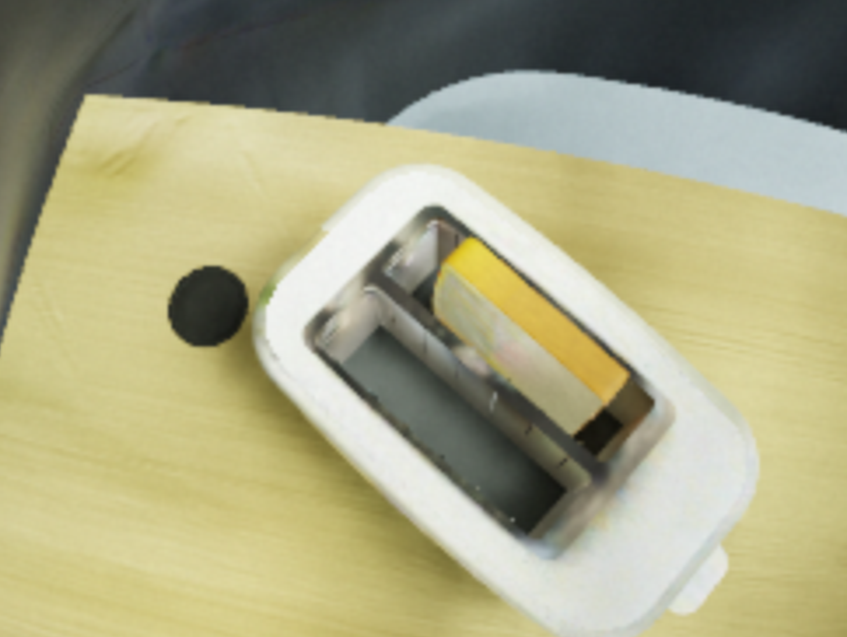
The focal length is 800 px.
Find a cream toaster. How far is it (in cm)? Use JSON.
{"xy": [628, 488], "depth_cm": 32.9}
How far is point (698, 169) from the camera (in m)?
1.361
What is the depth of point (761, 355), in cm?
51.6
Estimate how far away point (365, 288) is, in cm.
35.3
